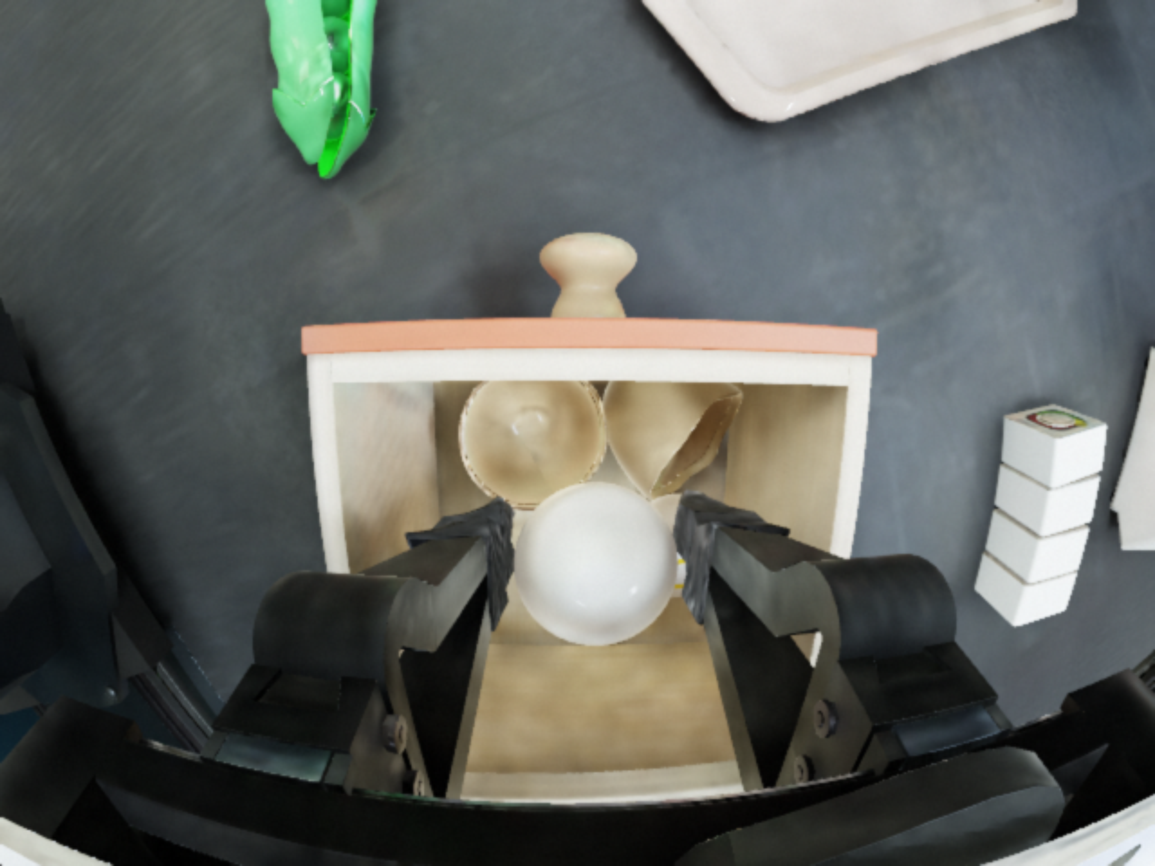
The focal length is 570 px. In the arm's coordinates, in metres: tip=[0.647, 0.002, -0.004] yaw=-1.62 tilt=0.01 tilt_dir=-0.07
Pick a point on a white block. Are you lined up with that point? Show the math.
White block: at (1063, 552)
Where the gripper would land: (591, 477)
Gap right in the image ≈ 0.207 m
Gap up in the image ≈ -0.041 m
Image right, in the arm's axes = (cos(yaw), sin(yaw)) = (cos(-1.62), sin(-1.62)) = (-0.049, -0.999)
Image up, in the arm's axes = (-sin(yaw), cos(yaw)) = (0.999, -0.049)
Move = gap right · image right + gap up · image up = 0.207 · (-0.049, -0.999) + (-0.041) · (0.999, -0.049) = (-0.051, -0.205) m
New position = tip + move = (0.647, 0.002) + (-0.051, -0.205) = (0.596, -0.203) m
Length of the move = √((-0.051)² + (-0.205)²) = 0.211 m
Lined up (within 0.02 m)? 0.211 ≥ 0.02, so no
